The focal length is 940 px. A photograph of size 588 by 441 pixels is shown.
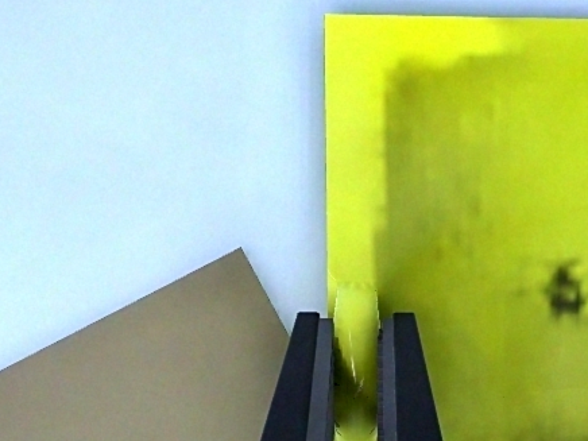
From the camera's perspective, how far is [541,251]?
21.4 cm

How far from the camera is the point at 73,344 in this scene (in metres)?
0.226

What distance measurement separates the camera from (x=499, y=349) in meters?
0.214

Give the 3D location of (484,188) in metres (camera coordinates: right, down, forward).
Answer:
(0.043, -0.007, 0.209)

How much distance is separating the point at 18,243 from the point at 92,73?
0.043m

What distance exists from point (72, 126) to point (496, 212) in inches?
3.90

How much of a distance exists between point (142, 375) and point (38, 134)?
0.061 metres

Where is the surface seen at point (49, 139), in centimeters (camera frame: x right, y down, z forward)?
(-5.6, -1.8, 22.2)

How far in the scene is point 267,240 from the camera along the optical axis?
0.733ft

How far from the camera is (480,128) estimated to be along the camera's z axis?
0.683ft

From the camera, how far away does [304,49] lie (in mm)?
218

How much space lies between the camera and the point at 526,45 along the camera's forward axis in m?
0.208

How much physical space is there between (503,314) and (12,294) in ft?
0.376

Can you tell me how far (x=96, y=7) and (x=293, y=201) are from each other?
0.062 m

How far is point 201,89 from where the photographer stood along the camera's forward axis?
8.64 inches

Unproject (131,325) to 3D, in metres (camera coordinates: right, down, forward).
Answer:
(-0.038, 0.025, 0.225)

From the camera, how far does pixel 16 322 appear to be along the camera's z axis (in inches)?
8.97
